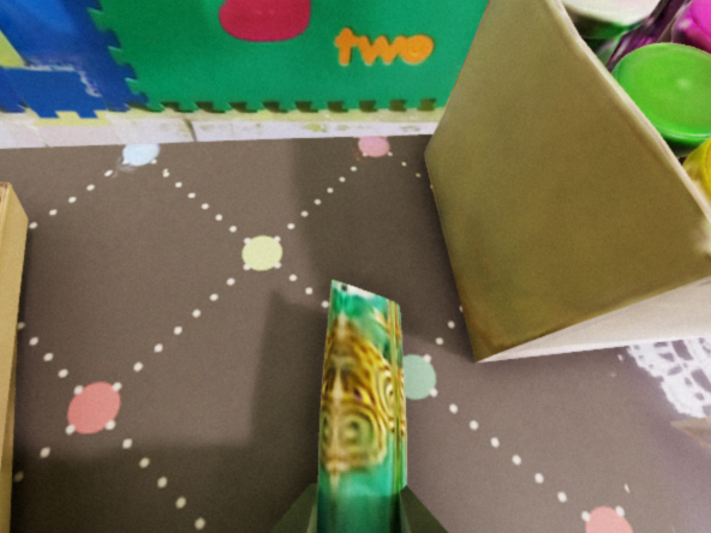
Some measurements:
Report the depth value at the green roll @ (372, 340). about 9.2 cm
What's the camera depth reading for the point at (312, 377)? about 12.5 cm
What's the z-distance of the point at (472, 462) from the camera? about 11.8 cm
